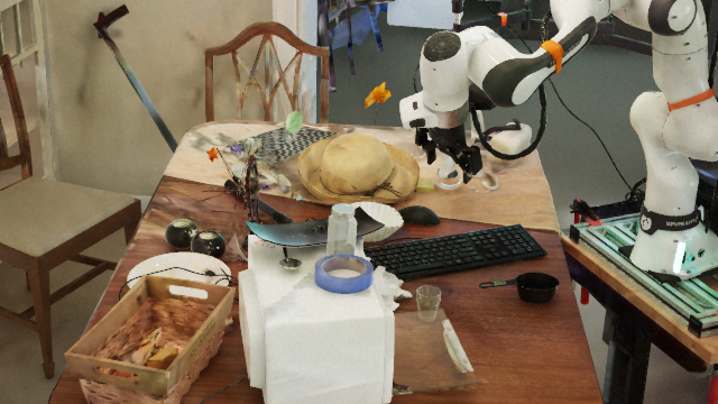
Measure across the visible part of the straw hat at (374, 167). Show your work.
True size ≈ 31.9 cm
Edges: (298, 169), (419, 166)
Size in pixels = √((419 − 298)² + (169 − 166)²) = 121 px
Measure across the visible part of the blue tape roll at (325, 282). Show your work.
True size ≈ 10.7 cm
Edges: (314, 273), (373, 273)
Size in pixels = 373 − 314 = 59 px
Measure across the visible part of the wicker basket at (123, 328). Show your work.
True size ≈ 20.9 cm
Edges: (117, 302), (195, 379)
Size in pixels = √((195 − 117)² + (379 − 302)²) = 110 px
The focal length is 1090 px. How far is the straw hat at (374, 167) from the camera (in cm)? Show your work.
Distance from the camera = focal length × true size / size in pixels = 1090 × 31.9 / 121 = 287.4 cm
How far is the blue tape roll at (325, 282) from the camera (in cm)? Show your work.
Distance from the camera = focal length × true size / size in pixels = 1090 × 10.7 / 59 = 197.7 cm
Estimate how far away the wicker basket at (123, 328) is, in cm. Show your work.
Distance from the camera = focal length × true size / size in pixels = 1090 × 20.9 / 110 = 207.1 cm
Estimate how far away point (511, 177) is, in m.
2.946
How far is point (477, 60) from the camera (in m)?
2.003
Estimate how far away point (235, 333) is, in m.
2.198
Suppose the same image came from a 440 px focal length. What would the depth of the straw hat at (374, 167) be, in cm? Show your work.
Distance from the camera = focal length × true size / size in pixels = 440 × 31.9 / 121 = 116.0 cm
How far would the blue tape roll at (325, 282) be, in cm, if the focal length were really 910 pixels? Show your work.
Distance from the camera = focal length × true size / size in pixels = 910 × 10.7 / 59 = 165.0 cm
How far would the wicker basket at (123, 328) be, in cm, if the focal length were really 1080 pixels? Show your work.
Distance from the camera = focal length × true size / size in pixels = 1080 × 20.9 / 110 = 205.2 cm
